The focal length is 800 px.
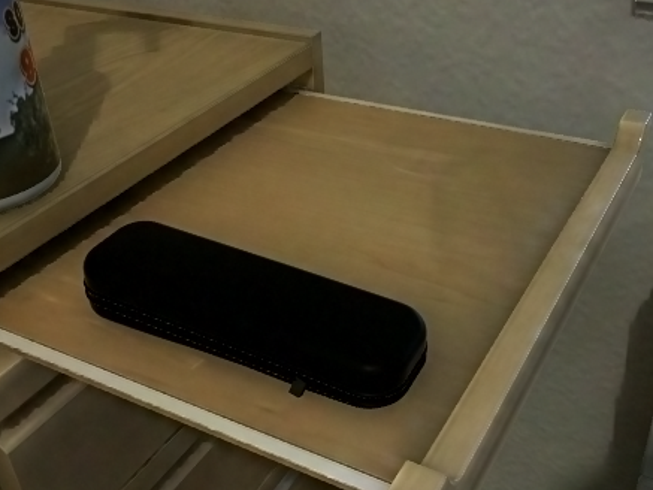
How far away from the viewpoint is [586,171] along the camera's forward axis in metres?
0.530

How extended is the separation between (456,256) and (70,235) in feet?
0.768

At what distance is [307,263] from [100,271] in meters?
0.115

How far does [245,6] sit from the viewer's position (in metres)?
0.817

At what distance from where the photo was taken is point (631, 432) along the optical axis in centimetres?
82.9

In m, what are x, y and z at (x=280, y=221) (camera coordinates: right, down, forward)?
(-0.028, -0.014, 0.496)

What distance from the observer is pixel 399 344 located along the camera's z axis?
35.6cm

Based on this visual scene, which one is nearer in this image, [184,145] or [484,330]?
[484,330]

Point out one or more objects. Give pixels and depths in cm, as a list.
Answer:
- black elongated case (356, 324): 36.4 cm

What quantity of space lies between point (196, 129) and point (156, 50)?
0.475ft

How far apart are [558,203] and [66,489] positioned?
1.136 ft

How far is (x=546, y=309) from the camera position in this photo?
0.399m

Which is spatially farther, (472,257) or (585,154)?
(585,154)

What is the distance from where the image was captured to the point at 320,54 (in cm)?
66.7

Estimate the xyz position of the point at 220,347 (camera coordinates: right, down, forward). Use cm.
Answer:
(-5.1, 4.9, 38.2)

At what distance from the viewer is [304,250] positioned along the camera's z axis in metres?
0.467

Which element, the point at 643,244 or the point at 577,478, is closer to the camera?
the point at 643,244

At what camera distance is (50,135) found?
455 mm
